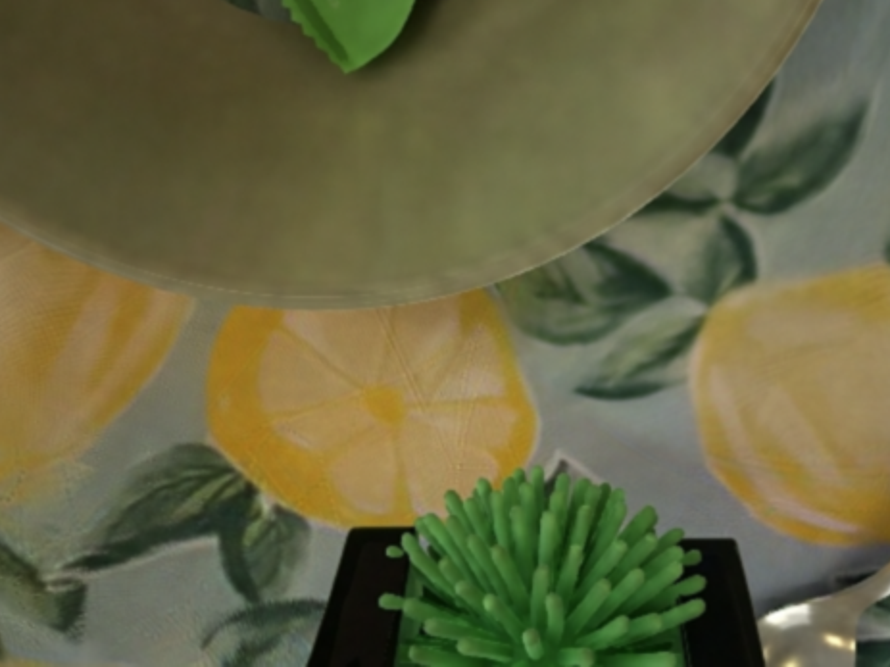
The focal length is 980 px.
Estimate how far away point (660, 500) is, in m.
0.230
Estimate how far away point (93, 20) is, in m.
0.161
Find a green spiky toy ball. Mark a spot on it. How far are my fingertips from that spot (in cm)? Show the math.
Where the fingertips would meet: pixel (543, 613), depth ≈ 10.6 cm
Green spiky toy ball: pixel (485, 587), depth ≈ 9.4 cm
Forward = object depth - fingertip depth = 9.4 - 10.6 = -1.2 cm
Right of the fingertips ≈ -0.5 cm
Down from the fingertips ≈ -0.6 cm
Distance = √(forward² + right² + down²) = √((-1.2)² + (-0.5)² + (-0.6)²) = 1.4 cm
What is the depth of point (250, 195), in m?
0.153
